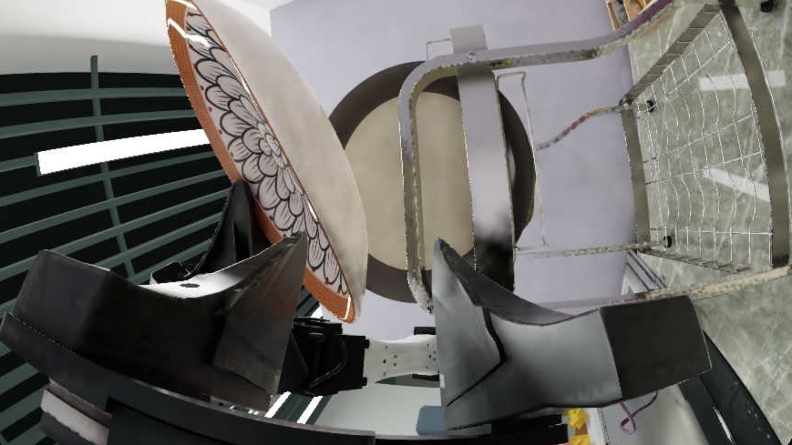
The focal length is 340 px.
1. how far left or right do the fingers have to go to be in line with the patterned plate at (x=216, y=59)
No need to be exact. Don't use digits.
eleven centimetres to the left
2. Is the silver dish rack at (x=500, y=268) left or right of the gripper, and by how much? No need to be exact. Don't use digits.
nine centimetres to the right
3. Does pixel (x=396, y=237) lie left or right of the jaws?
right
